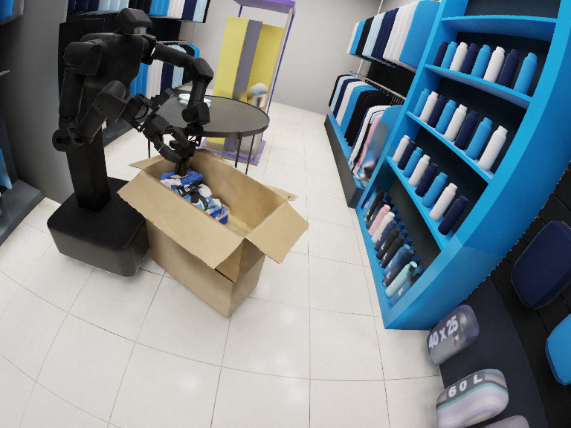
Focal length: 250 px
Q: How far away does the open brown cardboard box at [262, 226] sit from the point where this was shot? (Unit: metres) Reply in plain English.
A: The depth is 0.96 metres.
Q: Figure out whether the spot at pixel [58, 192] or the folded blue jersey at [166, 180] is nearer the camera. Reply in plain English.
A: That would be the folded blue jersey at [166, 180].
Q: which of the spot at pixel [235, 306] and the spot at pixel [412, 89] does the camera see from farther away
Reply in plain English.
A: the spot at pixel [412, 89]
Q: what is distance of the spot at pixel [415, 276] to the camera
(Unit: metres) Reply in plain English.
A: 1.32 metres or so.
